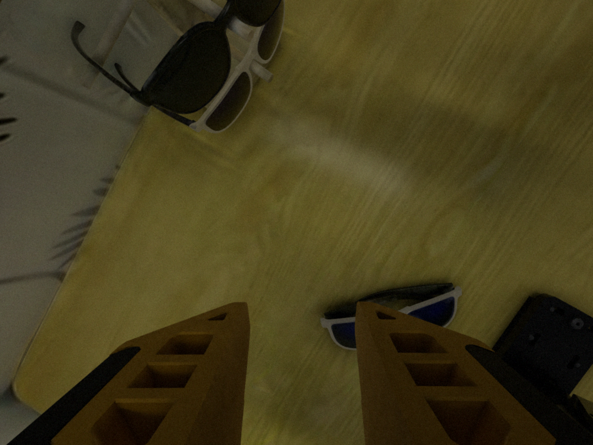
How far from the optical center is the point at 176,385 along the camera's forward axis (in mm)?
66

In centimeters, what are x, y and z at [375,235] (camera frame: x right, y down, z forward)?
(8.4, 1.4, 31.9)

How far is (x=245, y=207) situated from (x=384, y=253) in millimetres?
159

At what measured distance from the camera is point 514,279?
0.306 m

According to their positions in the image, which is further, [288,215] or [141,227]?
[141,227]

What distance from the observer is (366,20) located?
30.4 centimetres

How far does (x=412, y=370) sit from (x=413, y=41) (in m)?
0.332

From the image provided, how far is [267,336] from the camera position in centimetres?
34.1

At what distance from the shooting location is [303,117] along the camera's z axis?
31.8 centimetres

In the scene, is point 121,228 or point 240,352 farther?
point 121,228

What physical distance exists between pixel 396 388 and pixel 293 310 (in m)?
0.290

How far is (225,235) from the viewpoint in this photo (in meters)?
0.338

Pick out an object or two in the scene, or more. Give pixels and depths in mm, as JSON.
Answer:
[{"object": "black sunglasses", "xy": [175, 75], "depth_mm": 181}]

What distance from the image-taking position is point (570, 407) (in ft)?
0.731

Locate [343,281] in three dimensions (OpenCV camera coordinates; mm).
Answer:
(51, 64, 326)

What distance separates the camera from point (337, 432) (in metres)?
0.340

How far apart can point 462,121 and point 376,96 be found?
0.292 ft
